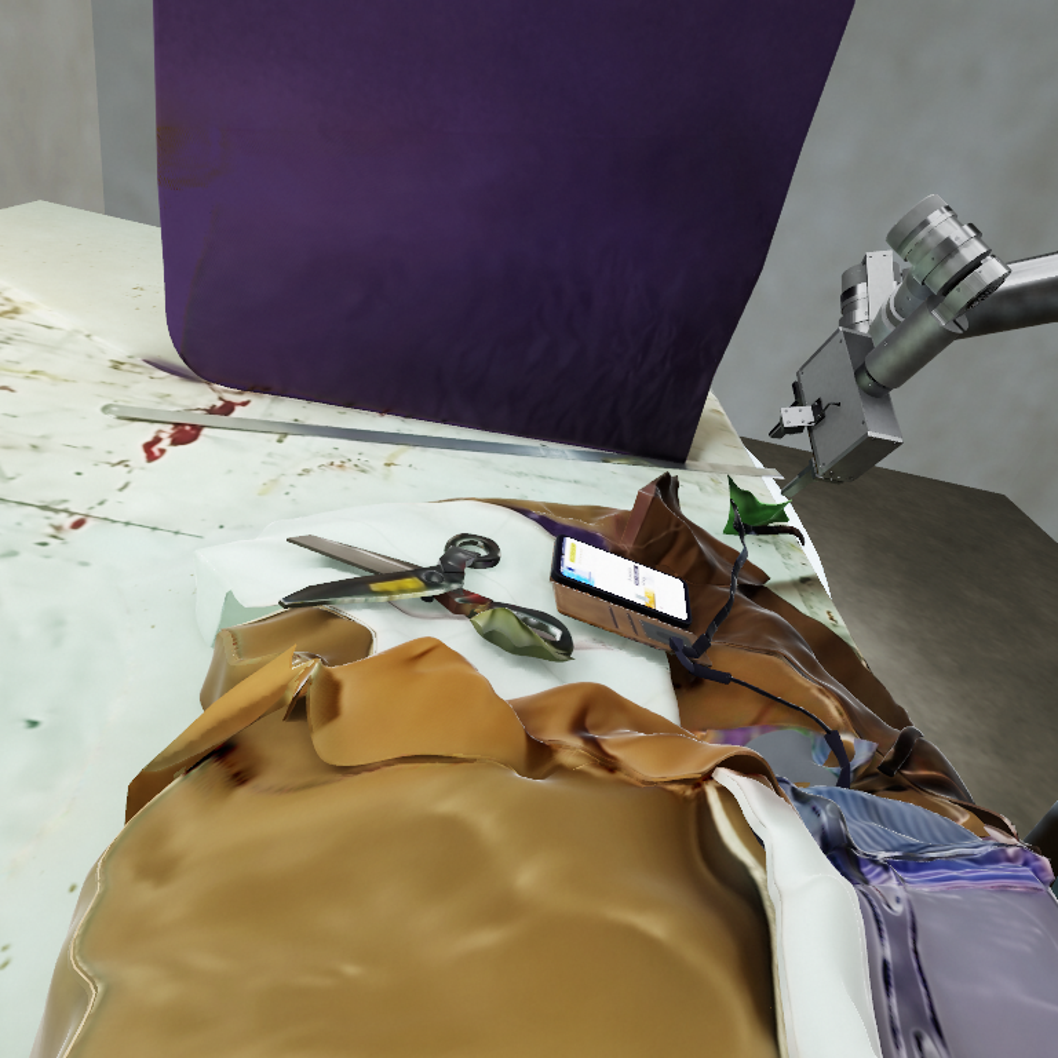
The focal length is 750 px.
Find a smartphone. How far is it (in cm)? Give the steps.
Pixel: (620, 594)
Endpoints: (551, 569), (691, 622)
Size in the image = √((691 − 551)² + (622 − 569)²) = 150 px
Physical size ≈ 16.5 cm
Depth = focal length × physical size ÷ size in the image = 750 × 16.5 ÷ 150 = 82.5 cm
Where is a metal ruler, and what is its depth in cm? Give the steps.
Pixel: (418, 438)
Endpoints: (108, 411), (778, 472)
Size in the image = √((778 − 108)² + (472 − 411)²) = 673 px
Physical size ≈ 102.0 cm
Depth = focal length × physical size ÷ size in the image = 750 × 102.0 ÷ 673 = 113.7 cm
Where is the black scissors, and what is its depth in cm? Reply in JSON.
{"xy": [427, 583], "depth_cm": 65.0}
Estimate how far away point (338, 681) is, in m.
0.419
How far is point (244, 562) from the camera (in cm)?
66.1
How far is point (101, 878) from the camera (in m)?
0.344
